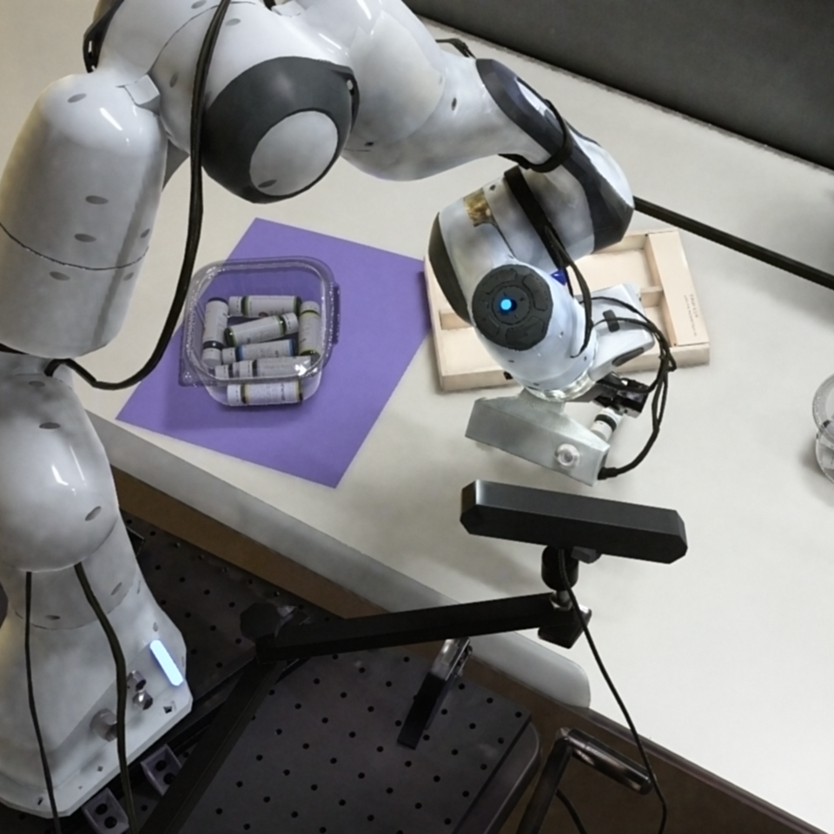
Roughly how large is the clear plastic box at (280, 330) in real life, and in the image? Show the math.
True size ≈ 16.7 cm
Endpoints: (181, 330), (339, 330)
Apparent size = 339 − 181 = 158 px
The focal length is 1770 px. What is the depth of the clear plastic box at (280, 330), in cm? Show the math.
Depth = focal length × true size ÷ apparent size = 1770 × 16.7 ÷ 158 = 187.1 cm
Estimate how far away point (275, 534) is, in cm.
178.1
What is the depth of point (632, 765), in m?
1.530
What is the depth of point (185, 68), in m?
1.173
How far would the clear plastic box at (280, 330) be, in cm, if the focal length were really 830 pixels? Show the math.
Depth = focal length × true size ÷ apparent size = 830 × 16.7 ÷ 158 = 87.7 cm
